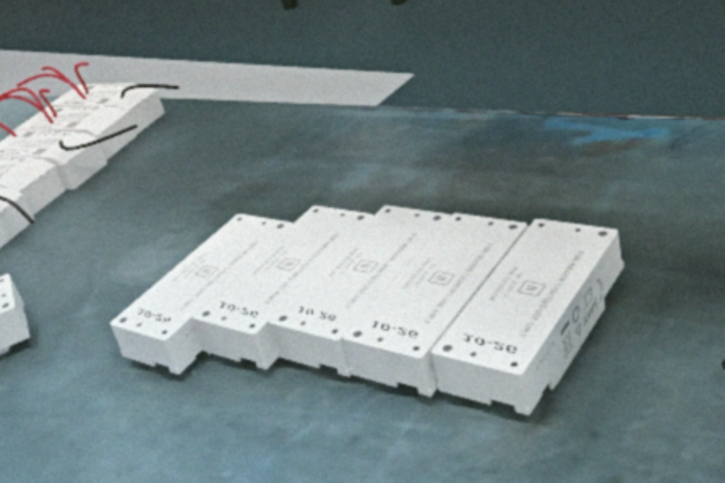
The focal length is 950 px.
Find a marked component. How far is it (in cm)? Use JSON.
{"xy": [172, 303], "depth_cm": 43.2}
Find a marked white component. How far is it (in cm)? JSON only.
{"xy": [524, 295], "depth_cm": 37.2}
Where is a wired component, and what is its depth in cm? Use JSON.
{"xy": [41, 177], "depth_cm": 61.5}
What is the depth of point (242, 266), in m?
0.445
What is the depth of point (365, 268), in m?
0.418
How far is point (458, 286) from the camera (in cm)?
38.9
